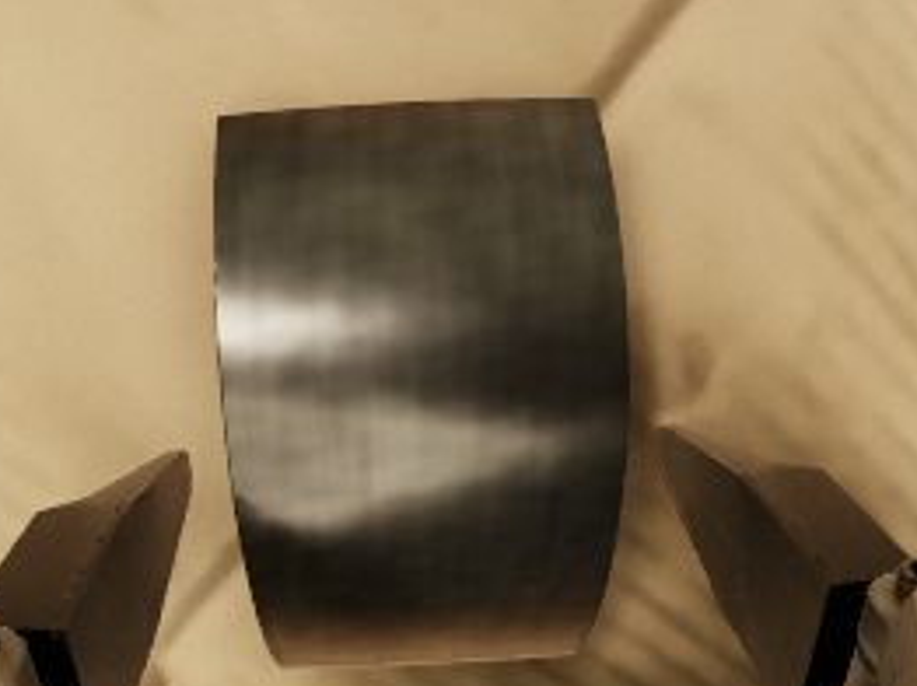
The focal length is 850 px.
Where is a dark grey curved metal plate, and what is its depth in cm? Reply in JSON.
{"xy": [390, 456], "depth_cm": 13.1}
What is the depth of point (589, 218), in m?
0.125
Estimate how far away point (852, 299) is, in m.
0.143
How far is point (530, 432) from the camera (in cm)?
12.9
